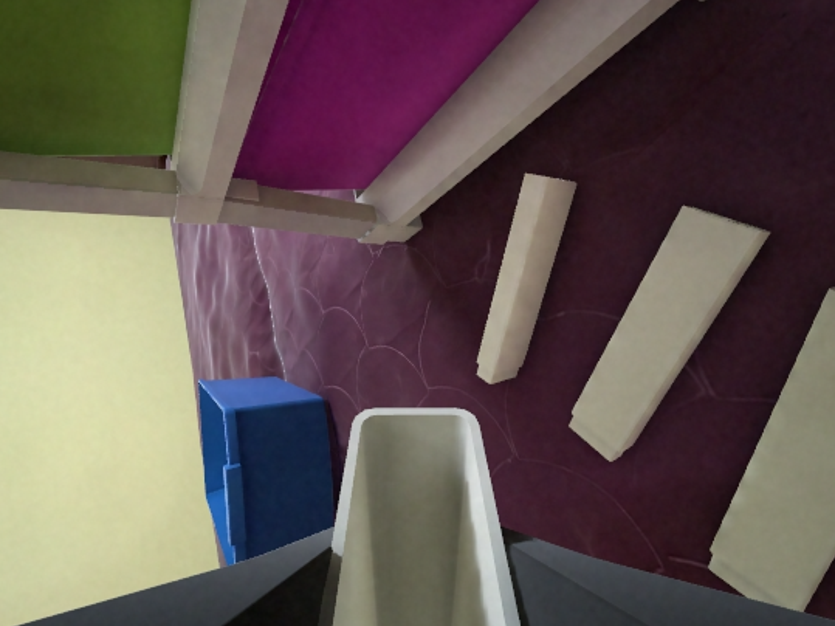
**is the gripper right of the white plastic leg at [550, 217]
(yes/no)**
No

**What is the projected distance from the fingertips to the white plastic leg at [550, 217] along the approach direction?**
20.3 cm forward.

**Looking through the gripper camera, what's the vertical distance between the gripper's aim line and the white plastic leg at [550, 217]?**
Target offset 10.8 cm up.

